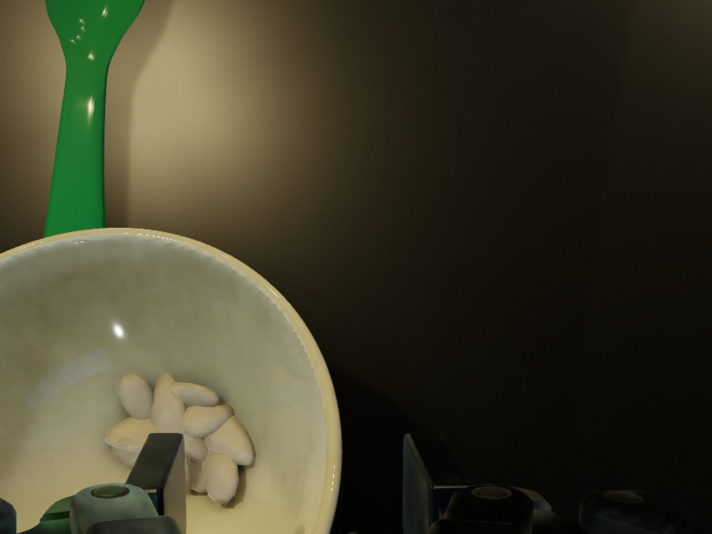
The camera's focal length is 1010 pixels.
In the gripper frame, what's the up/down move from the current aim to pixel (500, 381), in meters? Leave out the unit. Positive means down.
Answer: -0.009
Range to the seed at (234, 431), in meters? Leave out the unit.
Answer: 0.247
Give me the in-plane correction for aiming the gripper at pixel (174, 298). Answer in meters. Leave out the unit. Positive means left and down.
Answer: [+0.027, -0.031]
Distance from the end of the fingers to pixel (146, 198), please. Answer in meters. Leave out the unit.
Answer: 0.116
